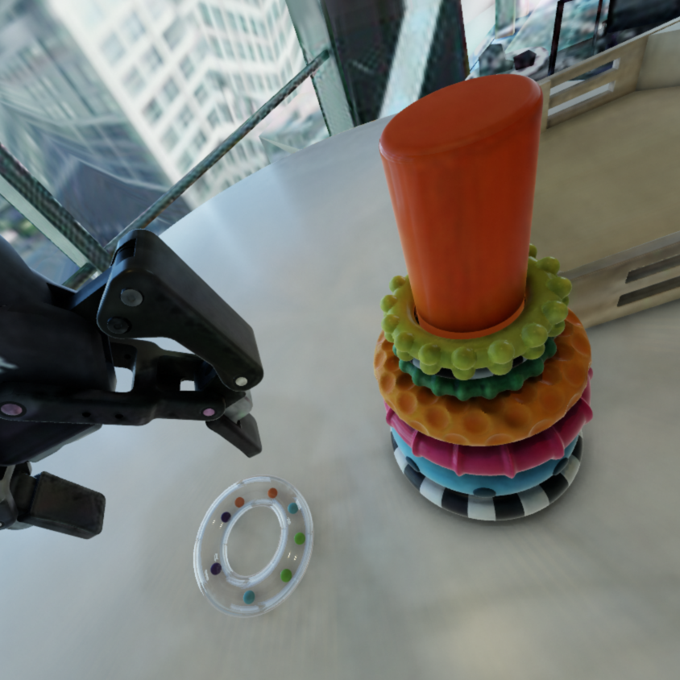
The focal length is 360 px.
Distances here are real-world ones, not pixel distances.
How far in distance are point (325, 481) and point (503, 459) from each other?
0.436 ft

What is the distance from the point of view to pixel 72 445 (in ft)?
1.157

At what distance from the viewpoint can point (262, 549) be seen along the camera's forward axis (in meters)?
0.226

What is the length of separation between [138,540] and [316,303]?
0.858ft

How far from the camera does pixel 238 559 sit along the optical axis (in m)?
0.226

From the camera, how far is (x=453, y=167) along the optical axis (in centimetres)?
8.9

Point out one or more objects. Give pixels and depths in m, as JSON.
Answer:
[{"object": "clear ring", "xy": [288, 553], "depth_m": 0.199}]

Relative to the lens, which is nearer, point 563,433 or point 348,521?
point 563,433

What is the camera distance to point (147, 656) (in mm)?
203

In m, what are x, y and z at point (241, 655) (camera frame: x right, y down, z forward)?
(-0.057, 0.182, 0.190)

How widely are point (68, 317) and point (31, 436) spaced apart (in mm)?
51

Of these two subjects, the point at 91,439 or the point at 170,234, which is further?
the point at 170,234

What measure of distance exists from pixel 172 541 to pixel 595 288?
33.5 cm

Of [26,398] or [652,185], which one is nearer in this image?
[26,398]

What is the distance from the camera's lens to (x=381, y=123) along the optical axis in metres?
0.628

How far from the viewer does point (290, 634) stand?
0.625 feet

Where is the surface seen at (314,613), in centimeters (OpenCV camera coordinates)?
(-1.5, 15.7, 19.4)

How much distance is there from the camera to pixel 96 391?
108 millimetres
